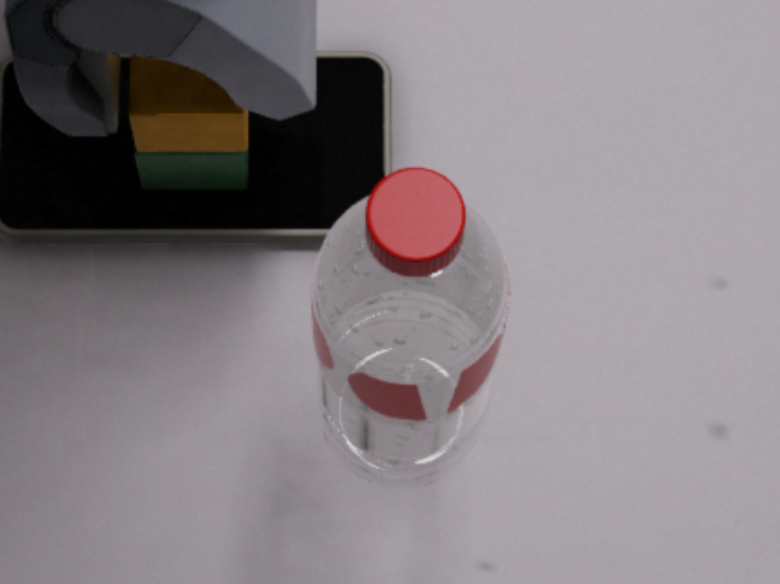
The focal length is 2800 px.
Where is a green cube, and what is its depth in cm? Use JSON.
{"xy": [179, 170], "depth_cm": 104.2}
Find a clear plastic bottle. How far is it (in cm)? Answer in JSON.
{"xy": [418, 389], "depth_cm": 90.4}
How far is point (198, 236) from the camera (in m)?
1.059
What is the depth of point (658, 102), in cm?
109.7
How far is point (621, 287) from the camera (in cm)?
107.2
